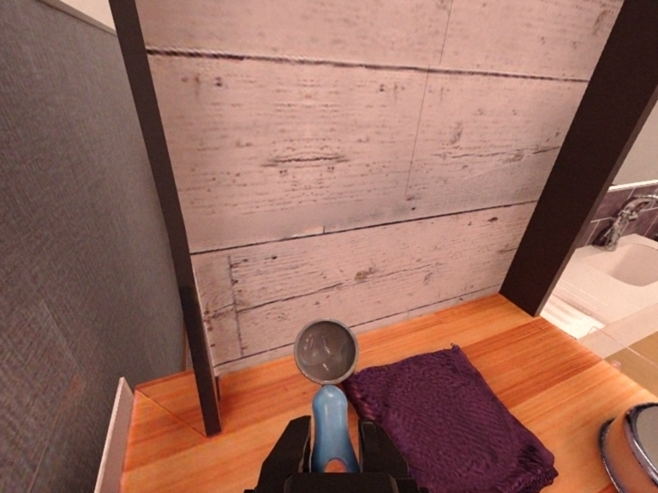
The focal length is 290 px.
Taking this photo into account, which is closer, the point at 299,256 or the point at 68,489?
the point at 299,256

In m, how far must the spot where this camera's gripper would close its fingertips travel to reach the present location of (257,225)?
0.130

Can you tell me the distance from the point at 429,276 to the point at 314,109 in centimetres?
19.5

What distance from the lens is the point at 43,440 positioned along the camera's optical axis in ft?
0.717

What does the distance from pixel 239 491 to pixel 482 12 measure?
33.1 cm

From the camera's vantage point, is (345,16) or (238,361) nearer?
(345,16)

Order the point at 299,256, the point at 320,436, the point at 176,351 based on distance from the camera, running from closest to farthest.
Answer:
the point at 320,436
the point at 299,256
the point at 176,351

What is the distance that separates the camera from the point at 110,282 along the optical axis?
1.316 ft

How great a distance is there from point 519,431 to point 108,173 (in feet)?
2.012

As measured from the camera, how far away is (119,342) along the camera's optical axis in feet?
1.303

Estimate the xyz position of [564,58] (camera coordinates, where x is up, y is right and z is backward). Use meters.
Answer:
(0.143, 0.179, -0.222)

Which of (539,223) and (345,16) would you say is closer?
(345,16)

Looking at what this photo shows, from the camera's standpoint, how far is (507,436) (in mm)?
201

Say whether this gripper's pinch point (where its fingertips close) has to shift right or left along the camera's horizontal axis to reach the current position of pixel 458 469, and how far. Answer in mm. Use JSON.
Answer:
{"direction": "right", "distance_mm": 78}

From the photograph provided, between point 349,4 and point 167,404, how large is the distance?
289 mm

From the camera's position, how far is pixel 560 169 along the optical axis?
274 mm

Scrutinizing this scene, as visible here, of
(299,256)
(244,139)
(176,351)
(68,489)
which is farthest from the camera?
(176,351)

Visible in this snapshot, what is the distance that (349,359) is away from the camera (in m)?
0.171

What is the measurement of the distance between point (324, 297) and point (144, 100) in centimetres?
18.4

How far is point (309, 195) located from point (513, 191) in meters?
0.204

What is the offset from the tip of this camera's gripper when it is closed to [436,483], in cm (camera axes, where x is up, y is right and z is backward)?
(-4.5, 6.1, -3.3)

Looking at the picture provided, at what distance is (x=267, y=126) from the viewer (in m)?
0.165

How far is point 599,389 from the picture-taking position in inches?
9.82

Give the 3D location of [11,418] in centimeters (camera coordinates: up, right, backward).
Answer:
(-11.3, -21.0, -19.3)

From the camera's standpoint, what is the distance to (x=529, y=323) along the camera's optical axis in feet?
1.036

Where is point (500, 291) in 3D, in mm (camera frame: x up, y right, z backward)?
(-55, 210, -356)

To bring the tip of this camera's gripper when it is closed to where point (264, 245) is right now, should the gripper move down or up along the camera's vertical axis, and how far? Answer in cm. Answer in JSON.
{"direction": "up", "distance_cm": 9.5}
